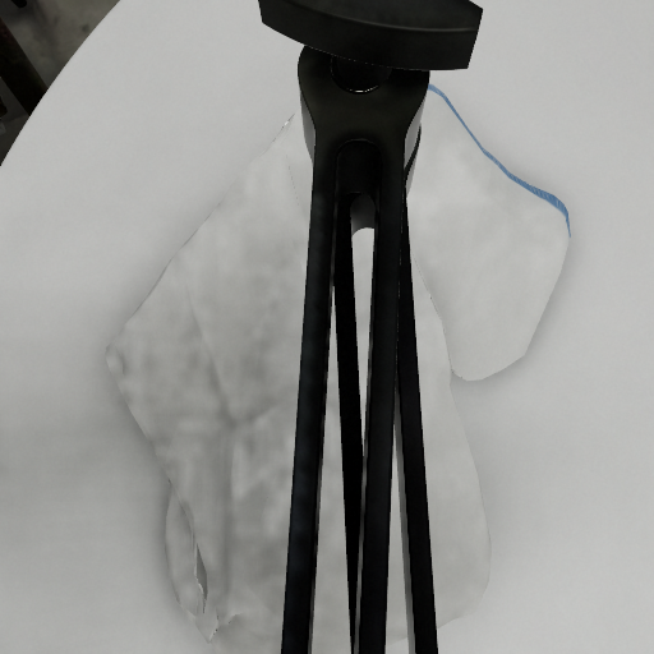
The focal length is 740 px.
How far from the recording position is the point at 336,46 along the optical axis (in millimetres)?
127

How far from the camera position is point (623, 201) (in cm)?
39.0

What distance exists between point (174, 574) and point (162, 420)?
0.072 metres

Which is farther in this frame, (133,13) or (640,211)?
(133,13)

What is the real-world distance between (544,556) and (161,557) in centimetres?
18.5

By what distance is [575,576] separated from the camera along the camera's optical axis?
1.153 feet

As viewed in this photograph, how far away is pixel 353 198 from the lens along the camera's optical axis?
0.537 feet

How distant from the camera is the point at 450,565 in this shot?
295 mm

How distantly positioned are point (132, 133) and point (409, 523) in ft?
1.056

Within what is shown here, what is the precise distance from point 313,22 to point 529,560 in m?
0.299

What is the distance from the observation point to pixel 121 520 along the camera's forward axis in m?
0.363

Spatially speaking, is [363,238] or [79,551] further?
[79,551]

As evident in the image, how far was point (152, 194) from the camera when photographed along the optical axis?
0.399m

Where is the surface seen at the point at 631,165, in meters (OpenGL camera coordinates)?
(0.163, 0.086, -0.394)

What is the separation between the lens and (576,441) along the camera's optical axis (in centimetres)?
36.5

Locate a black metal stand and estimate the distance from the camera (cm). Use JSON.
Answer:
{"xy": [382, 107], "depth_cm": 14.0}

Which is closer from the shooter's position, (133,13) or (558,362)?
(558,362)

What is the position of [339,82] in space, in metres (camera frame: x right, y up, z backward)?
(0.002, 0.046, -0.139)
